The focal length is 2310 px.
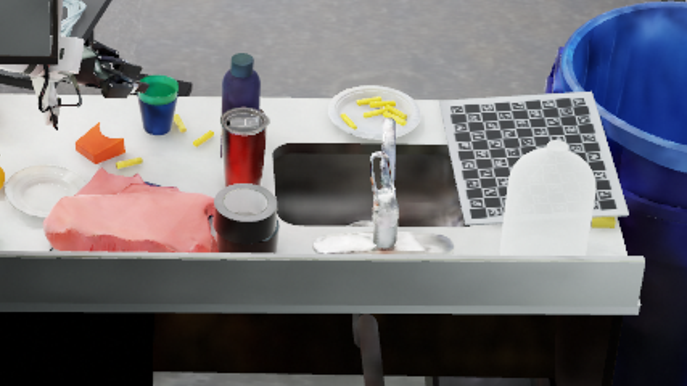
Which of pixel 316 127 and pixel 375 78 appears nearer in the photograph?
pixel 316 127

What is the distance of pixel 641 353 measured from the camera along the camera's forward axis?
4.980 metres

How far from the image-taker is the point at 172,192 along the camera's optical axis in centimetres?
426.0

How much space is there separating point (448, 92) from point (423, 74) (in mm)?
102

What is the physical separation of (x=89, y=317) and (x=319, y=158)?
0.638 meters

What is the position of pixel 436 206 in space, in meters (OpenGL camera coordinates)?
(0.185, -0.027, -4.581)

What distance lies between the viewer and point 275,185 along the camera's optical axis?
4.532 meters

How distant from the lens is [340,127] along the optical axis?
4503 millimetres

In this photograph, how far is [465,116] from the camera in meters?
4.567

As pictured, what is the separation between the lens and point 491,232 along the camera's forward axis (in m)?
4.289

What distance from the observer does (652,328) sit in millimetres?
4930

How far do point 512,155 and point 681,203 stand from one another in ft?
1.447

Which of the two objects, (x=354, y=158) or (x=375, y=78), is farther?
(x=375, y=78)

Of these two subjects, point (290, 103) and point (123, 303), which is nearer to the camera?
point (123, 303)

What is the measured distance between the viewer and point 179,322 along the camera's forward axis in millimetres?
4634

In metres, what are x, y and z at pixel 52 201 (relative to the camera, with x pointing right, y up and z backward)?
(-0.537, -0.016, -4.277)

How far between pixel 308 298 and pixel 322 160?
0.502 m
